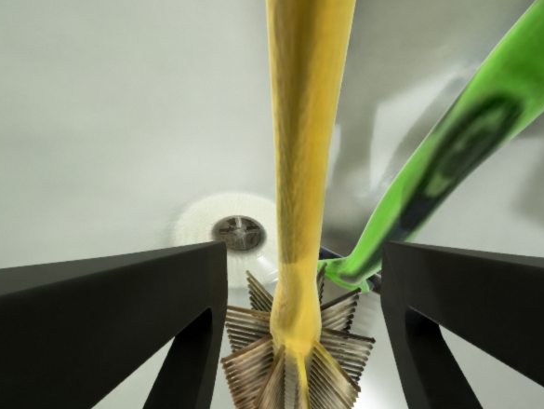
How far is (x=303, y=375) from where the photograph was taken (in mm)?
95

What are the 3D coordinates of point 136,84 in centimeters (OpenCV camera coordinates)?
(-3.2, -2.9, 7.8)

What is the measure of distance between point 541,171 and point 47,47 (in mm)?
120

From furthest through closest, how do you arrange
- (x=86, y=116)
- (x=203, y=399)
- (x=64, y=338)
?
1. (x=86, y=116)
2. (x=203, y=399)
3. (x=64, y=338)

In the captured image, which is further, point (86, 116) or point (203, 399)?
point (86, 116)

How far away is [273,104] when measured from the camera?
0.046 meters

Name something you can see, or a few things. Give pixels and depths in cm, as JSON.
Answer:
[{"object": "green razor", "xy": [441, 169], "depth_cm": 7.1}]

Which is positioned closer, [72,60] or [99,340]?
[99,340]

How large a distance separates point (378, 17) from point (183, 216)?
0.106 meters

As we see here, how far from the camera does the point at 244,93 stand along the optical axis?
87mm

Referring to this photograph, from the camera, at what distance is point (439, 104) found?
3.33 inches

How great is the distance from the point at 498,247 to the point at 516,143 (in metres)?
0.041

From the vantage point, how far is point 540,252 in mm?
106

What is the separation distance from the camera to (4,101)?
0.234 feet

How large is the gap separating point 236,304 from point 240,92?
4.45 inches

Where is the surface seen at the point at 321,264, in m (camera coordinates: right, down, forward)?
(0.018, 0.019, 0.124)

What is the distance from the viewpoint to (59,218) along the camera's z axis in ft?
0.374

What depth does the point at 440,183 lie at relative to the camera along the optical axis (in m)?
0.074
